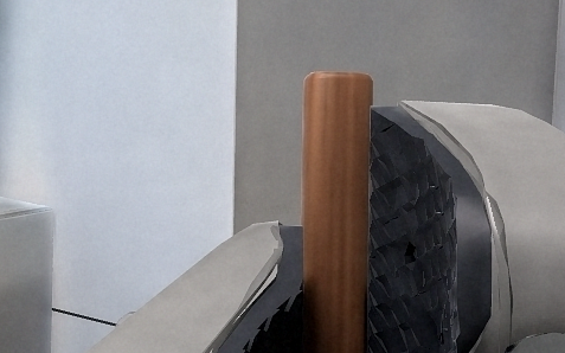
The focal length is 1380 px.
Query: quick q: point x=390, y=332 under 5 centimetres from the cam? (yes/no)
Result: No
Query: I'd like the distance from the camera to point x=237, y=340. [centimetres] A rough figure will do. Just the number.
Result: 12
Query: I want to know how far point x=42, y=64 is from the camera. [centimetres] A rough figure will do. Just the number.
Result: 94
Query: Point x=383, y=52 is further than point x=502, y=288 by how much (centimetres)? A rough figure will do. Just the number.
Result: 85
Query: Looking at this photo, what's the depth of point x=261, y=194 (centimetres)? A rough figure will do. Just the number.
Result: 87
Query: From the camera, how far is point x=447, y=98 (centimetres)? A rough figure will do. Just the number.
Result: 103
